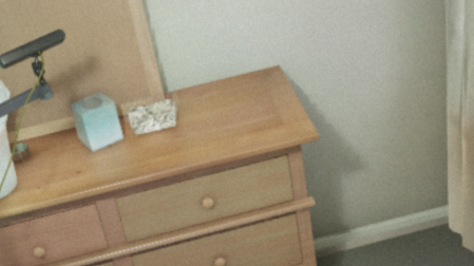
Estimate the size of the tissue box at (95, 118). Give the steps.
Actual size ≈ 17.1 cm
Edge pixels: (87, 97), (106, 145)
Size in the image = √((106 - 87)² + (145 - 97)²) = 52 px
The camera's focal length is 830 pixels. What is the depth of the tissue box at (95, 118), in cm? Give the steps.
Distance from the camera = focal length × actual size / size in the image = 830 × 17.1 / 52 = 272.9 cm
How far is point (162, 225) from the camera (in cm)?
262.0
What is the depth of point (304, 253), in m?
2.79
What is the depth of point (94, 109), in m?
2.56
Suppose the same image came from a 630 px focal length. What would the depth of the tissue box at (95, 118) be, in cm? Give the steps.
Distance from the camera = focal length × actual size / size in the image = 630 × 17.1 / 52 = 207.2 cm
